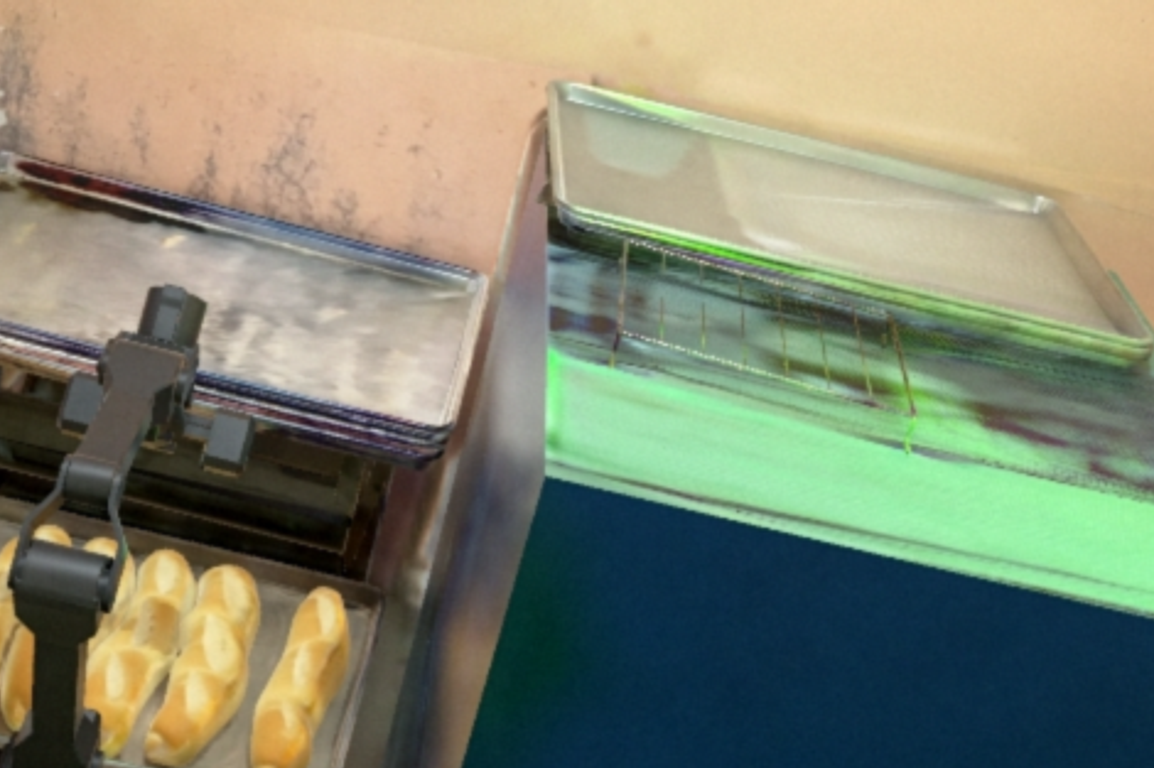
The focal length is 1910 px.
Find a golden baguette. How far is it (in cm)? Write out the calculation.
Location: (219, 602)
Edge pixels: (177, 659), (247, 680)
Span in pixels = sqrt((247 - 177)^2 + (680 - 659)^2) = 73 px
True span ≈ 7.9 cm
Depth = focal length * true span / span in pixels = 1910 * 7.9 / 73 = 206.7 cm
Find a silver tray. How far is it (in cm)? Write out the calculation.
Location: (1022, 276)
Edge pixels: (550, 141), (1109, 274)
Span in pixels = sqrt((1109 - 550)^2 + (274 - 141)^2) = 575 px
True span ≈ 66.2 cm
Depth = focal length * true span / span in pixels = 1910 * 66.2 / 575 = 219.9 cm
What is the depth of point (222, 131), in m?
2.416
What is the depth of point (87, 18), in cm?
235.3
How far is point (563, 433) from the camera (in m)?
1.596
